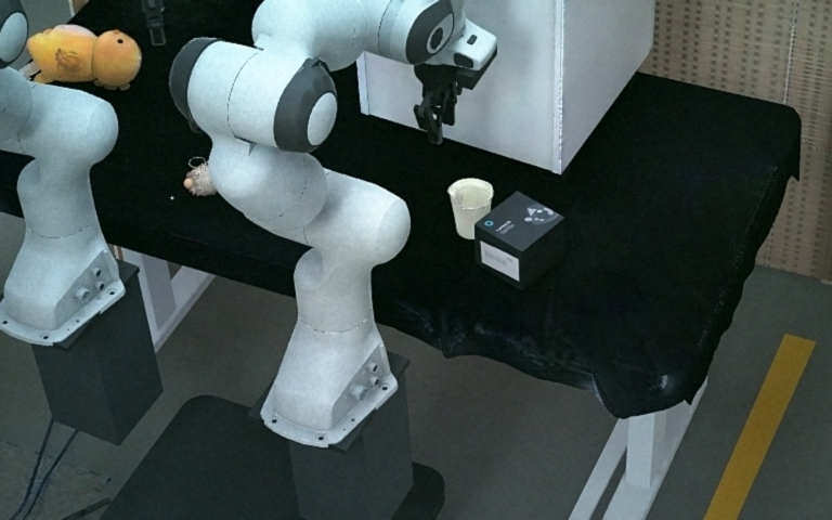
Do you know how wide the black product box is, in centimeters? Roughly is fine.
15 centimetres
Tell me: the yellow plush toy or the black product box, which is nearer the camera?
the black product box
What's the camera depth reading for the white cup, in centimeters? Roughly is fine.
289 centimetres
